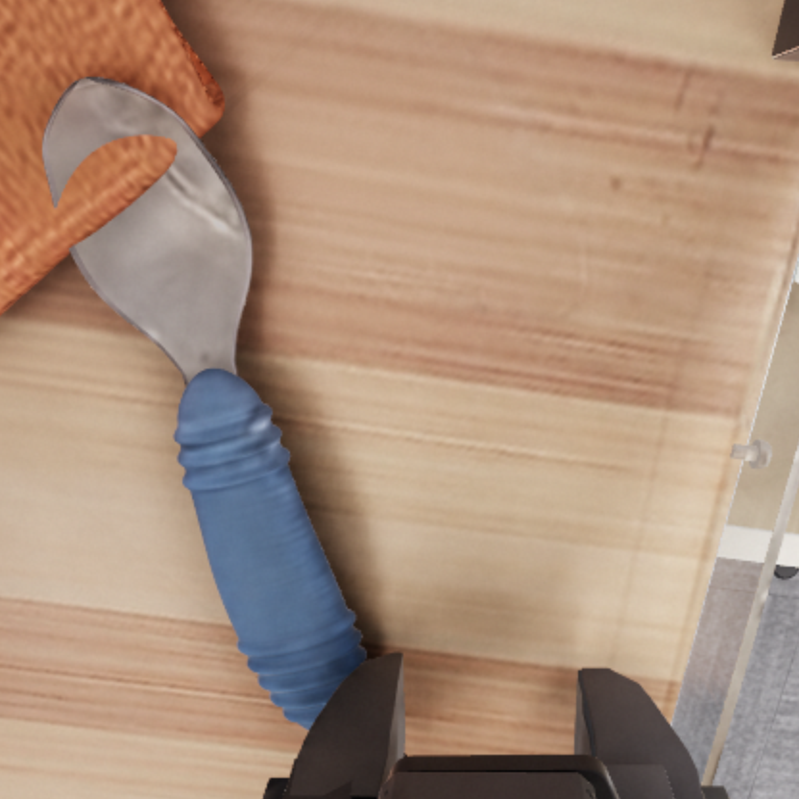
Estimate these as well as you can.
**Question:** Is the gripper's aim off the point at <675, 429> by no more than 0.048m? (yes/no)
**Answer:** no

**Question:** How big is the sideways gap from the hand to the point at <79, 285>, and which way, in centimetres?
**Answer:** left 7.5cm

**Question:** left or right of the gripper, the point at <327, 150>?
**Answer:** left

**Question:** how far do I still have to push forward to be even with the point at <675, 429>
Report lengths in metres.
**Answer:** 0.007m

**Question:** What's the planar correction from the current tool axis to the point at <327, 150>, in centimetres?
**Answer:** left 2.8cm, then up 10.9cm

